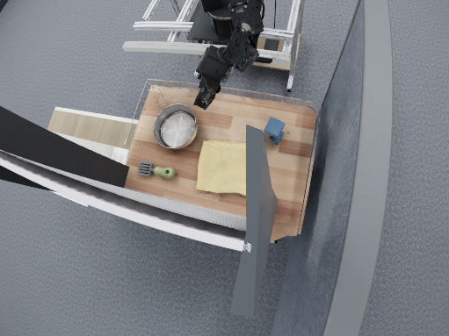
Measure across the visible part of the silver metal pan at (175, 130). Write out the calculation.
Physical size: about 8.6 cm
Opposite edges: (156, 117), (195, 115)
Size in the image = sqrt((195 - 156)^2 + (117 - 115)^2) = 39 px
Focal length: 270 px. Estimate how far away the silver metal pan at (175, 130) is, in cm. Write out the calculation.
Distance from the camera = focal length * physical size / size in the image = 270 * 8.6 / 39 = 59.5 cm
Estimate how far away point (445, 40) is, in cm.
128.9
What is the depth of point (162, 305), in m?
1.010
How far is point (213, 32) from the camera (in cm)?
61.0
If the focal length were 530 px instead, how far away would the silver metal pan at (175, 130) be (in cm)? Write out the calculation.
Distance from the camera = focal length * physical size / size in the image = 530 * 8.6 / 39 = 116.9 cm
